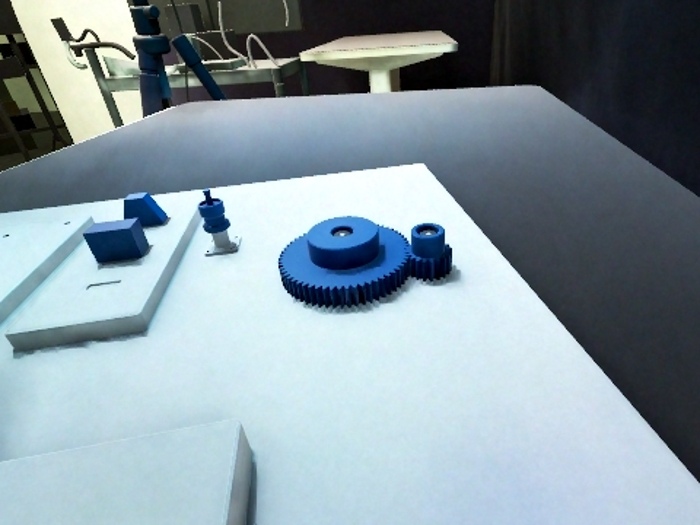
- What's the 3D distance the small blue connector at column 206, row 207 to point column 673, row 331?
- The actual distance between the small blue connector at column 206, row 207 and point column 673, row 331 is close to 214 millimetres.
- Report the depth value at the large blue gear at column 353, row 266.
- The range from the camera to the large blue gear at column 353, row 266 is 177 millimetres.
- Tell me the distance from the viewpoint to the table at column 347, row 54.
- From the viewpoint of this photo, the table at column 347, row 54 is 1539 millimetres away.
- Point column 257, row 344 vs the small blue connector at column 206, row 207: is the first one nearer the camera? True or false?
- true
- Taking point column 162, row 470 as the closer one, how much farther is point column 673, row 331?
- Seen from the camera, point column 673, row 331 lies further off than point column 162, row 470 by about 44 millimetres.
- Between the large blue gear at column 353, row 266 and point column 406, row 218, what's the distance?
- The straight-line distance between the large blue gear at column 353, row 266 and point column 406, row 218 is 75 millimetres.
